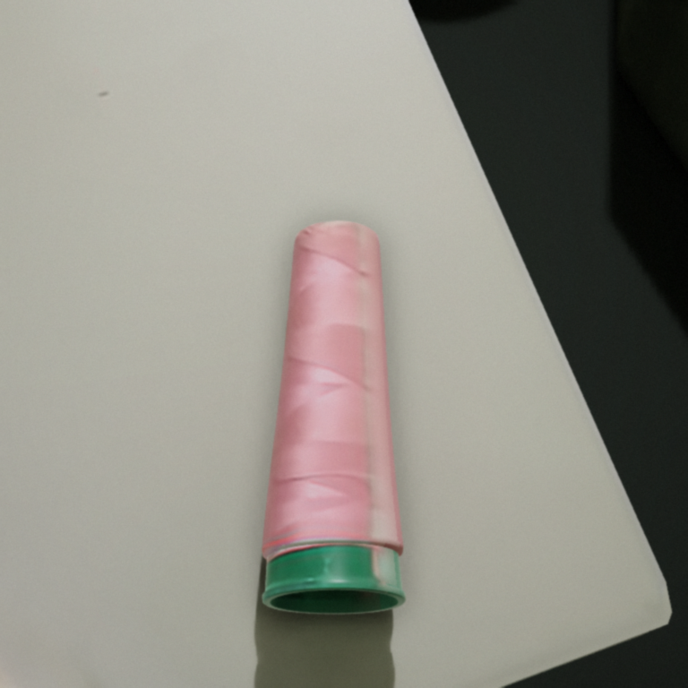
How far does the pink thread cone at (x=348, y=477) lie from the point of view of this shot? 45.4 cm
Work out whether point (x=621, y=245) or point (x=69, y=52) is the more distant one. point (x=621, y=245)
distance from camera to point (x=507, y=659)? 47.9 cm
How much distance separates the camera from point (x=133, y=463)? 48.7 cm
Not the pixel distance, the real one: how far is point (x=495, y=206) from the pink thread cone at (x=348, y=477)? 10.7 cm
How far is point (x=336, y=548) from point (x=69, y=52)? 17.8 cm
